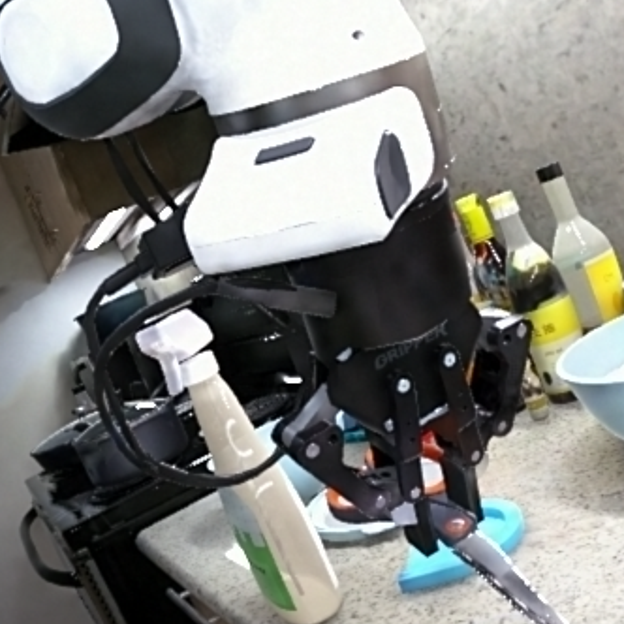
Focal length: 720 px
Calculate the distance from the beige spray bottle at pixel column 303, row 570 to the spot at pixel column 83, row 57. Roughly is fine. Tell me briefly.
It's about 41 cm.
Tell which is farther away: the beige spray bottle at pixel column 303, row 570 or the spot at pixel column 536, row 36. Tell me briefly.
The spot at pixel column 536, row 36 is the more distant one.
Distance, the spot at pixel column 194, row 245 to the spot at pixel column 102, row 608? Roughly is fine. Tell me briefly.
91 cm or so.
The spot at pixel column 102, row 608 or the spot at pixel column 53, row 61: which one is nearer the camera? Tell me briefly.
The spot at pixel column 53, row 61 is the nearer one.
